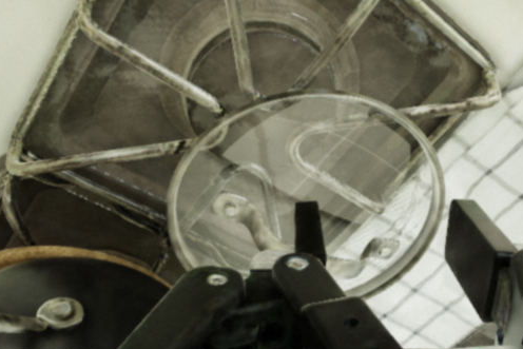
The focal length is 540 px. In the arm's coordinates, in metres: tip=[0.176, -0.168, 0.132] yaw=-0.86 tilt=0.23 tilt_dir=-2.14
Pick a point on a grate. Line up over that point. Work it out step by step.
Grate: at (202, 98)
Going straight down, the gripper lands at: (321, 62)
Error right in the picture ≈ -0.062 m
Error up in the picture ≈ -0.018 m
Picture right, in the arm's axes = (cos(yaw), sin(yaw)) = (cos(-0.86), sin(-0.86)) = (0.652, -0.758)
Picture up, in the arm's axes = (-sin(yaw), cos(yaw)) = (0.758, 0.652)
Move = error right * picture right + error up * picture up = -0.062 * (0.652, -0.758) + (-0.018) * (0.758, 0.652) = (-0.054, 0.035) m
New position = tip + move = (0.176, -0.168) + (-0.054, 0.035) = (0.122, -0.133) m
Length of the move = sqrt((-0.054)^2 + 0.035^2) = 0.064 m
Lined up before the move (within 0.02 m)? 0.064 >= 0.02, so no
